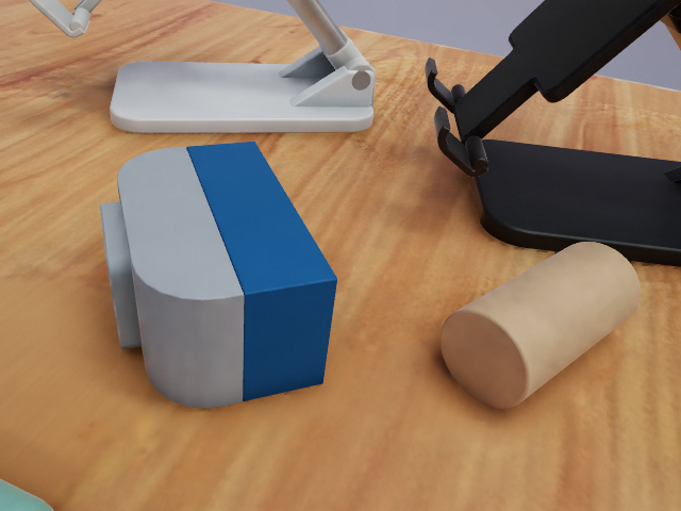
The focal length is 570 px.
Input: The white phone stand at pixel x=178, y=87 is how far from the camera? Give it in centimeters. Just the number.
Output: 25.1
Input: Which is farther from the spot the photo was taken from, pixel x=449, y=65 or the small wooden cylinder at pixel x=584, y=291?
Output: pixel x=449, y=65
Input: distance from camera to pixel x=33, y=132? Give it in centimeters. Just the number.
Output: 21.8
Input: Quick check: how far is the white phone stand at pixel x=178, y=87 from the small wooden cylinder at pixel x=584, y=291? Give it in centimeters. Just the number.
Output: 19.2
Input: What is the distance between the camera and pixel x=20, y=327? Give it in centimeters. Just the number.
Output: 13.7
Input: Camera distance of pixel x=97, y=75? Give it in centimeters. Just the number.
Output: 27.3
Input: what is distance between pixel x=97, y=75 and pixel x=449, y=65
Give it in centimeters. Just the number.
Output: 19.5
